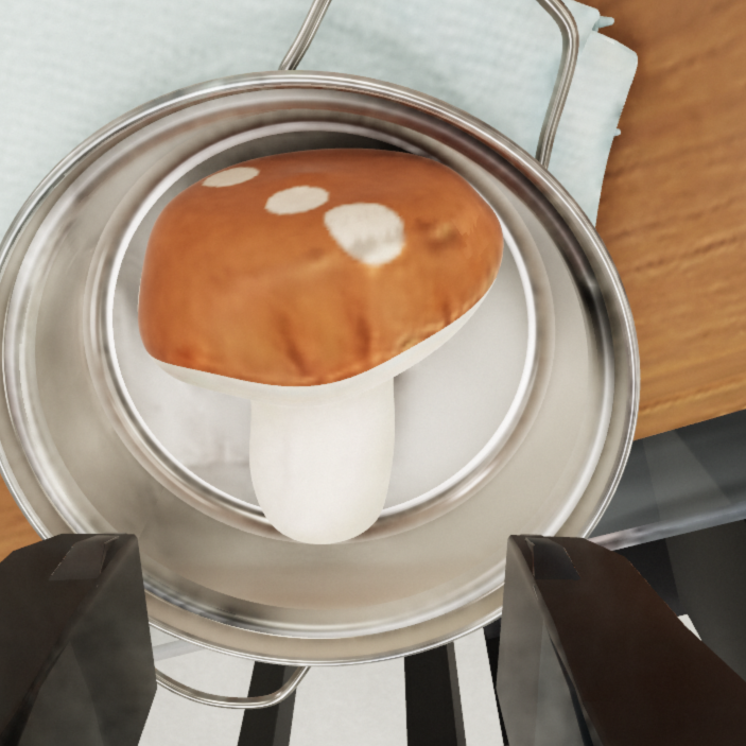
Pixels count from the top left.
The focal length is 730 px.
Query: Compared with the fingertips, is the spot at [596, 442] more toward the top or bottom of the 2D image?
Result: top
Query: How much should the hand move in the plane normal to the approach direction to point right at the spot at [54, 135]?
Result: 49 mm to the left, then 49 mm up
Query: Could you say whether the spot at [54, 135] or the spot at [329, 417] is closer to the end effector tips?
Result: the spot at [329, 417]
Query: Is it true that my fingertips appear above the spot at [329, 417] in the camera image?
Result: no
